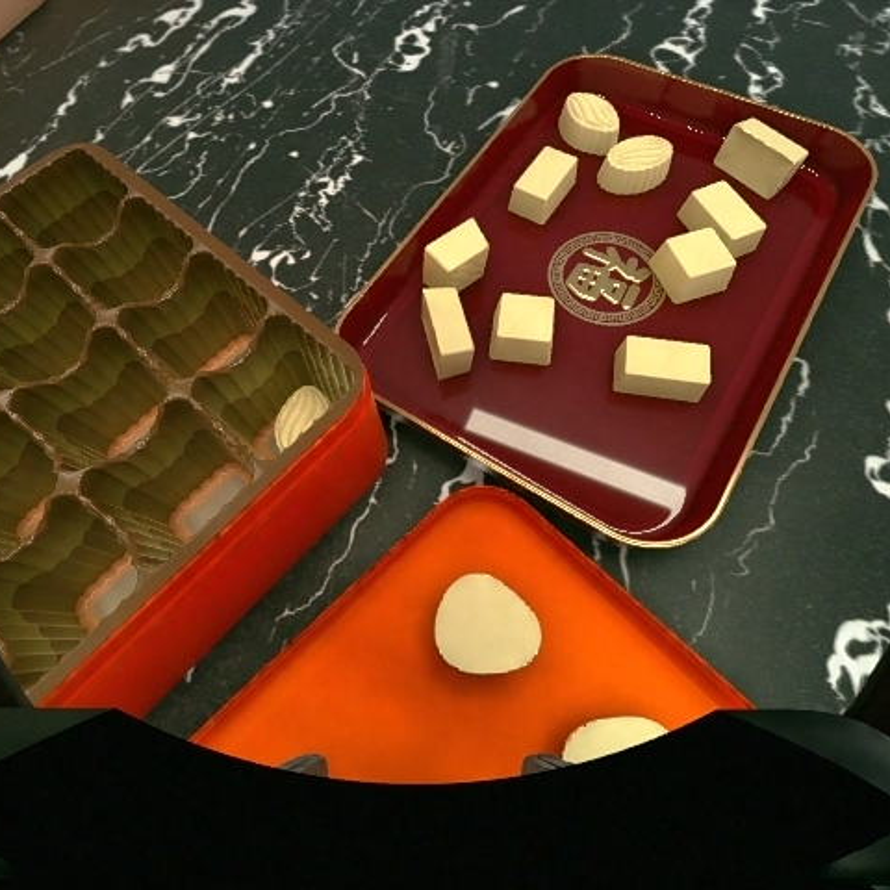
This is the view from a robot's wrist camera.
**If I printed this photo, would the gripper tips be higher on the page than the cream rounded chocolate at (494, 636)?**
No.

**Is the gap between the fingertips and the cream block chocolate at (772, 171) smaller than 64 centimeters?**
Yes

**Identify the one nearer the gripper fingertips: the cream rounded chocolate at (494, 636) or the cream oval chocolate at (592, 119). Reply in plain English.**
Of the cream rounded chocolate at (494, 636) and the cream oval chocolate at (592, 119), the fingers are closer to the cream rounded chocolate.

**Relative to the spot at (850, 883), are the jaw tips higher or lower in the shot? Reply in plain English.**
The jaw tips are higher in the shot.

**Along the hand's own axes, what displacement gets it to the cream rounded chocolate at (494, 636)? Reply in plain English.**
In the gripper's frame, the offset from the fingertips to the cream rounded chocolate at (494, 636) is 2.3 centimeters right, 1.6 centimeters down and 5.8 centimeters forward.

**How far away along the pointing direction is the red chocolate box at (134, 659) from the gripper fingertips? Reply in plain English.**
Only counting the approach direction, the red chocolate box at (134, 659) is forward of the fingertip plane by 3.8 centimeters.

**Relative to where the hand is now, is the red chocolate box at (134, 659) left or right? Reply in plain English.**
To reach the red chocolate box at (134, 659), the hand has to go left.

